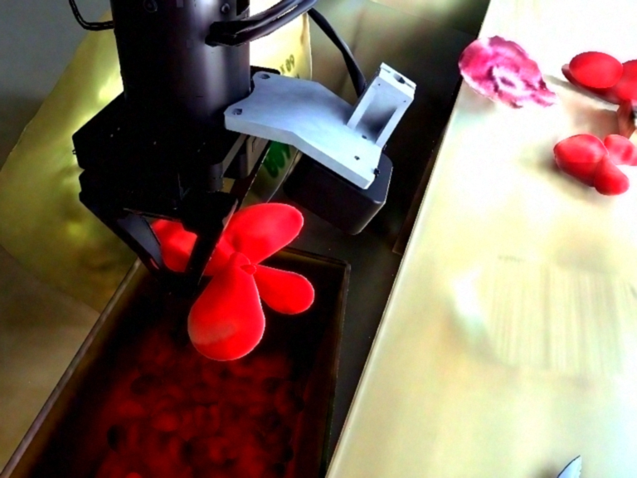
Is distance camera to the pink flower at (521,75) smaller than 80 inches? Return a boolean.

True

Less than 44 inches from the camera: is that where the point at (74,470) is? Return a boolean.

True

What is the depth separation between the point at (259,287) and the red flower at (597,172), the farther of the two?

~17.1 inches

